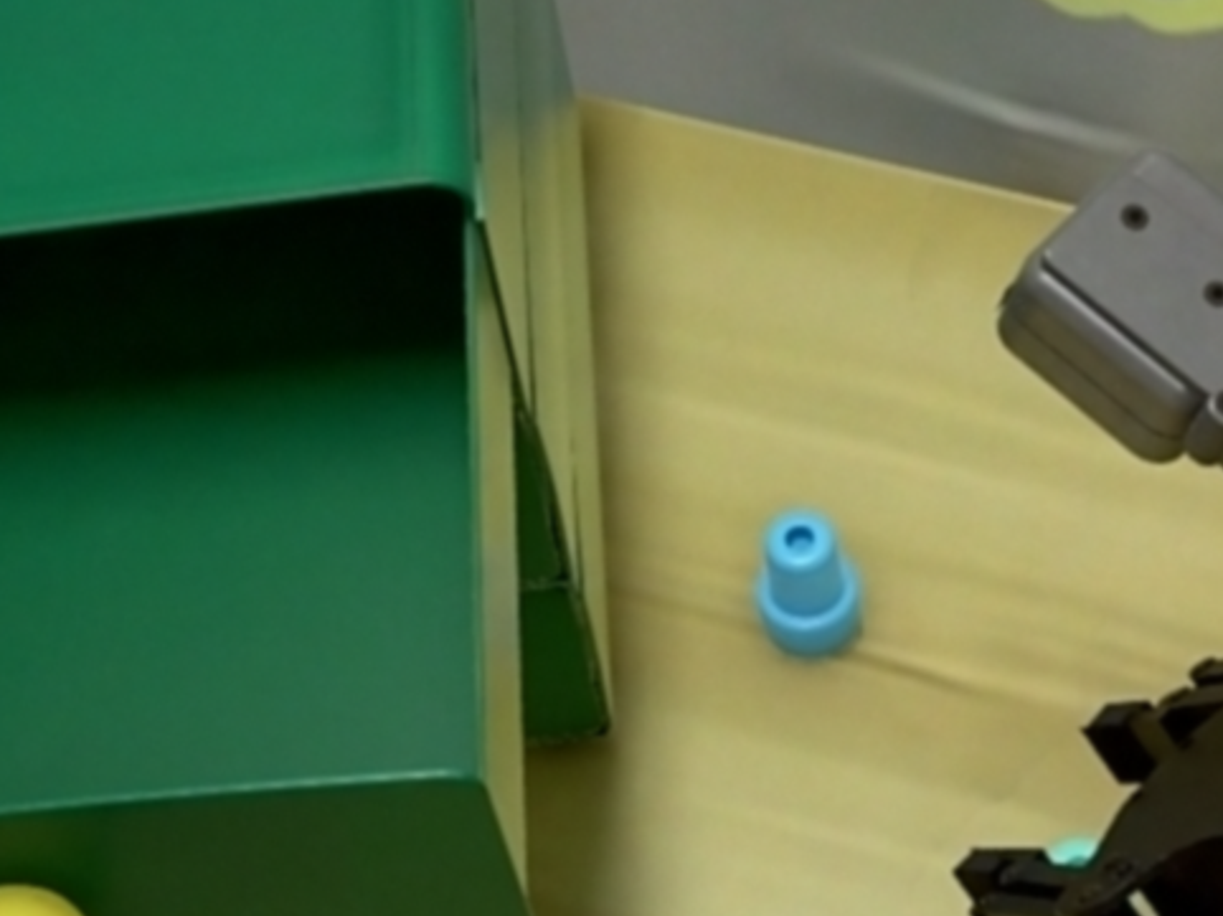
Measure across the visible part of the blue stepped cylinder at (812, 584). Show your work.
True size ≈ 2.7 cm
Opposite edges: (756, 584), (859, 584)
Size in pixels = 859 − 756 = 103 px
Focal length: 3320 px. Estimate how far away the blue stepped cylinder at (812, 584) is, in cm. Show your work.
Depth = focal length × true size ÷ size in pixels = 3320 × 2.7 ÷ 103 = 87.0 cm
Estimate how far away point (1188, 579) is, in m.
0.863
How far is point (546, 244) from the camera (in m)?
0.804
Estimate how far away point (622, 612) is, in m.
0.877
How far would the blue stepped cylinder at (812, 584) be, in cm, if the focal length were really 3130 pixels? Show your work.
Depth = focal length × true size ÷ size in pixels = 3130 × 2.7 ÷ 103 = 82.0 cm
